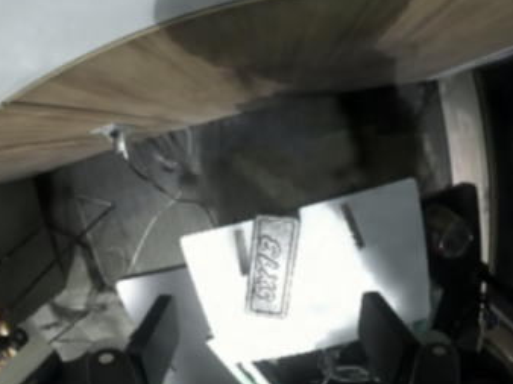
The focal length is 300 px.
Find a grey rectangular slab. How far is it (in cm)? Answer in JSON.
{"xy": [266, 270], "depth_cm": 32.4}
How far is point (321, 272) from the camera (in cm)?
34.6
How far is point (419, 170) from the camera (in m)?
1.082
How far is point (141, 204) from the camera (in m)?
1.191
